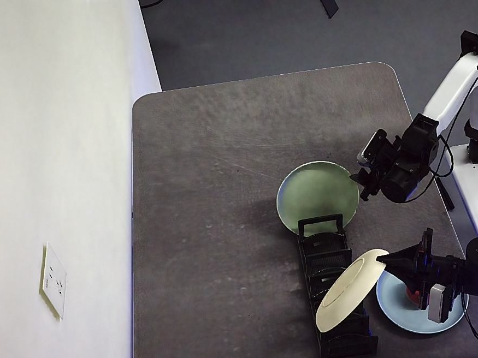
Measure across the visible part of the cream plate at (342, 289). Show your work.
Actual size ≈ 18.8 cm
Opposite edges: (318, 327), (383, 249)
Apparent size = √((383 - 318)² + (327 - 249)²) = 102 px
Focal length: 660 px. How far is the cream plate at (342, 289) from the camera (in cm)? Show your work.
Depth = focal length × actual size / apparent size = 660 × 18.8 / 102 = 121.6 cm
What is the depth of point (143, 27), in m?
2.479
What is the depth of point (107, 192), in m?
1.455
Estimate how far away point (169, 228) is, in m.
1.645
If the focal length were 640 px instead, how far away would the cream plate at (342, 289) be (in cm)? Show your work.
Depth = focal length × actual size / apparent size = 640 × 18.8 / 102 = 118.0 cm
